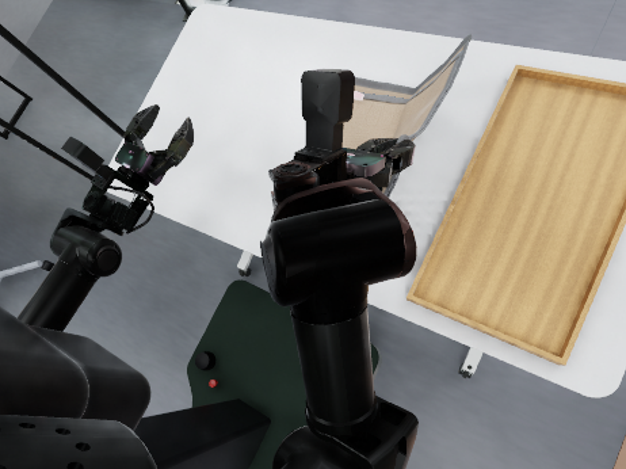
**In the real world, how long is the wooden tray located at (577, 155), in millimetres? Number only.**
480

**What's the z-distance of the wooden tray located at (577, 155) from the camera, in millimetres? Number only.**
615

